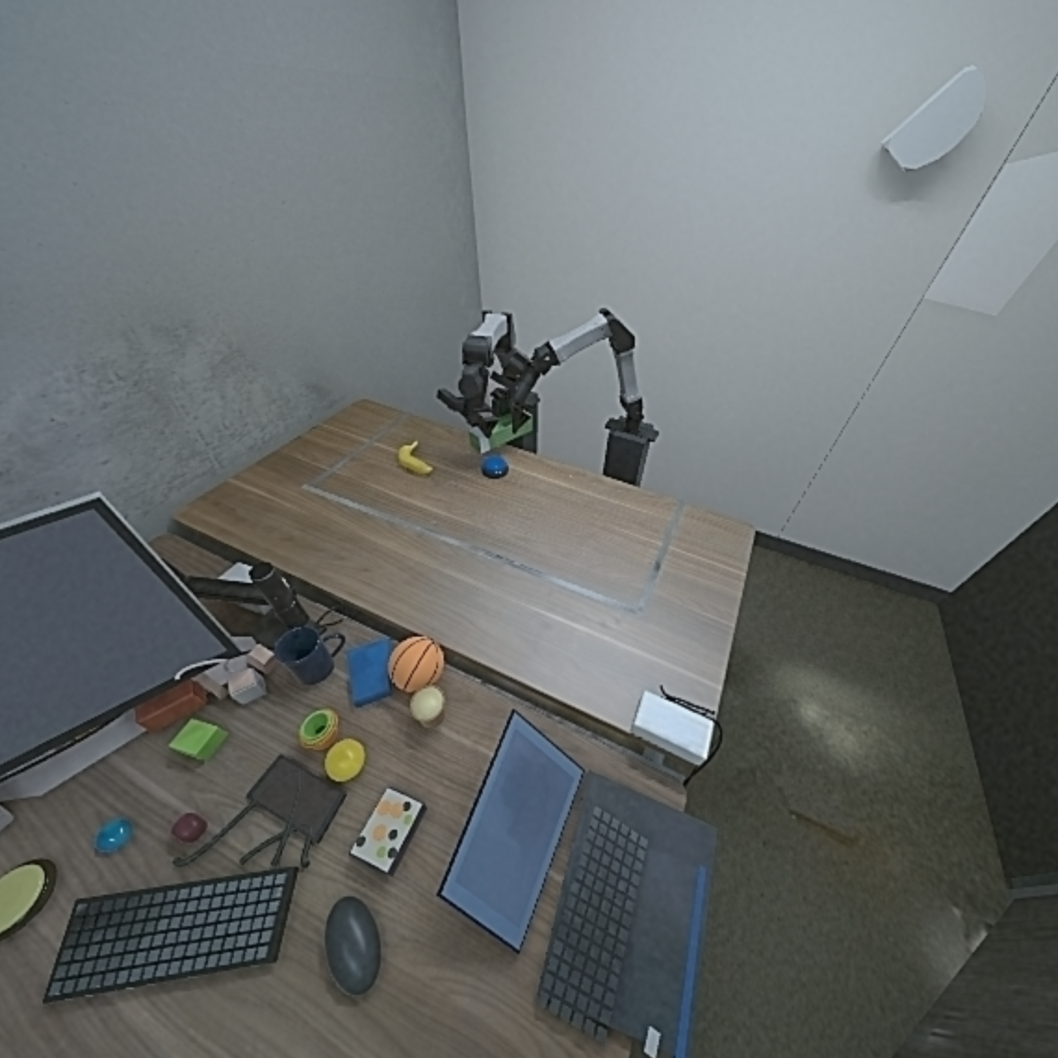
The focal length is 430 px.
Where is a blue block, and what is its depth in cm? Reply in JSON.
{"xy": [370, 682], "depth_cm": 89.6}
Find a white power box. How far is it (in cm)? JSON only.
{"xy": [680, 721], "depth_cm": 81.4}
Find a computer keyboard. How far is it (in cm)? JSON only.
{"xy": [240, 938], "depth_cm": 62.0}
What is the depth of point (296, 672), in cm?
86.4
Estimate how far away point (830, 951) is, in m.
1.273
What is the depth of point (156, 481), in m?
1.128
